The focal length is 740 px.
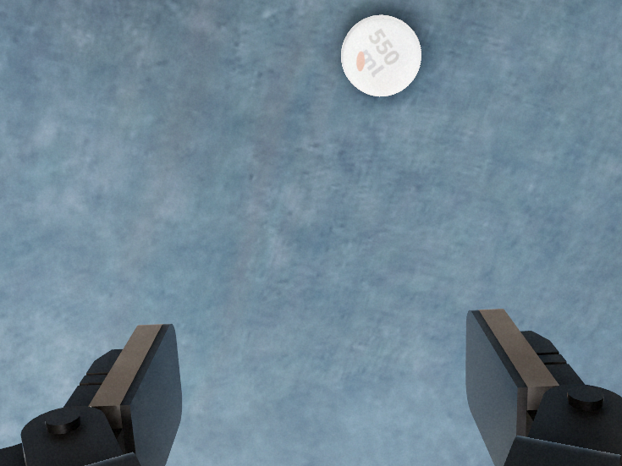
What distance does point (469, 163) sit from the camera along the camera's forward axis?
322mm

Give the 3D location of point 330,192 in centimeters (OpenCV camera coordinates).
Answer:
(0.9, -1.8, 32.6)

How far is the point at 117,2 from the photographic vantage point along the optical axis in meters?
0.304

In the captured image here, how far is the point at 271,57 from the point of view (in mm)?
310

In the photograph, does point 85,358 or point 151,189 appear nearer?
point 151,189

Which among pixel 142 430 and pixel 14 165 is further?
pixel 14 165

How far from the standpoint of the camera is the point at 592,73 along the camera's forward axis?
31.0cm

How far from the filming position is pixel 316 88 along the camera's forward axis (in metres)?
0.313

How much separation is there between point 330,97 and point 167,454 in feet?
0.665

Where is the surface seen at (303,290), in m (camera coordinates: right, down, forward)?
(-0.003, 0.026, 0.339)

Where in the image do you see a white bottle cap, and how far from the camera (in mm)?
(386, 41), 295 mm

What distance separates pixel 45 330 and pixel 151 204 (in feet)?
0.263

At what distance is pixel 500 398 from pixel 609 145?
8.81 inches

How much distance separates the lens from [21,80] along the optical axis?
1.029ft

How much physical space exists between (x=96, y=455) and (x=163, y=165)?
23.2 cm

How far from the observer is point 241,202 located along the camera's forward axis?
0.328 m

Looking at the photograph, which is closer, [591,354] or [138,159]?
[138,159]

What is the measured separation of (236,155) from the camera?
0.322 metres
